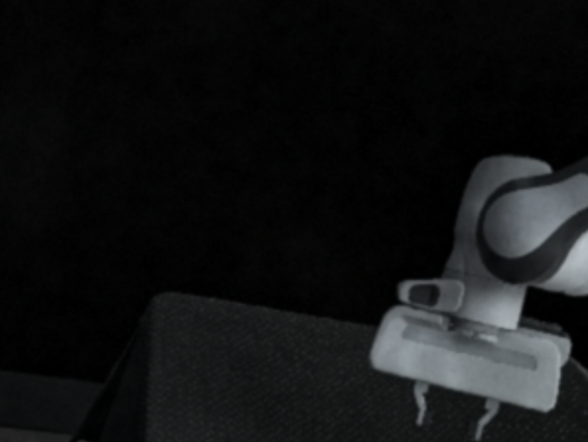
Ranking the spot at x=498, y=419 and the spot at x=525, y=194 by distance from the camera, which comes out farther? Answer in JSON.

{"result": "spot at x=498, y=419"}

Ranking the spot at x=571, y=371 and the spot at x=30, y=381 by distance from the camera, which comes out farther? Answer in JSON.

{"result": "spot at x=30, y=381"}

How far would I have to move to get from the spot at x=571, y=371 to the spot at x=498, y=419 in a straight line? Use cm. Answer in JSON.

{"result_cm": 18}

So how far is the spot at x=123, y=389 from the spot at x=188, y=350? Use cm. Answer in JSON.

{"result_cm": 15}

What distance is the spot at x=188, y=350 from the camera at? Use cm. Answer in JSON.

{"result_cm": 149}

